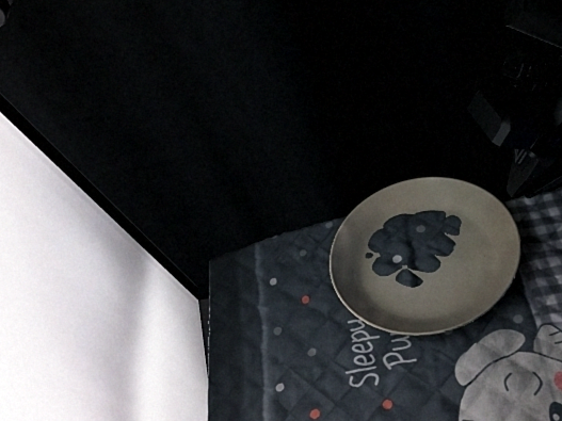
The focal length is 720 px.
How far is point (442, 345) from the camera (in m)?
0.693
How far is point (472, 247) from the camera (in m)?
0.754
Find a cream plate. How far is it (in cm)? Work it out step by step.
Position in the image: (443, 296)
Opposite edges: (329, 256), (520, 256)
Size in the image = 520 − 329 = 191 px
Physical size ≈ 19.7 cm
Distance from the camera = focal length × physical size ÷ size in the image = 720 × 19.7 ÷ 191 = 74.3 cm
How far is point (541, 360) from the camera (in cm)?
65.6
